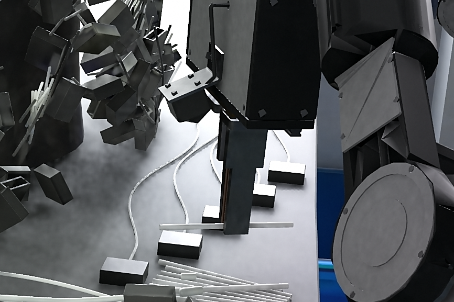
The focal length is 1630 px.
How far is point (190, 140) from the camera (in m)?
1.402
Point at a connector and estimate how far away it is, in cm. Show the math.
Location: (275, 168)
Endpoints: (268, 170), (304, 174)
Size in the image = sqrt((304 - 268)^2 + (174 - 170)^2) = 36 px
Real size ≈ 2.9 cm
Distance from the camera = focal length * real size / size in the image = 1630 * 2.9 / 36 = 131.3 cm
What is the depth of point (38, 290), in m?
1.075
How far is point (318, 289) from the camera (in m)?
1.124
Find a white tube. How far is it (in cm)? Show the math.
Location: (174, 226)
Endpoints: (159, 227), (223, 226)
Size in the image = sqrt((223 - 159)^2 + (227 - 226)^2) = 64 px
Real size ≈ 4.3 cm
Distance from the camera = focal length * real size / size in the image = 1630 * 4.3 / 64 = 109.5 cm
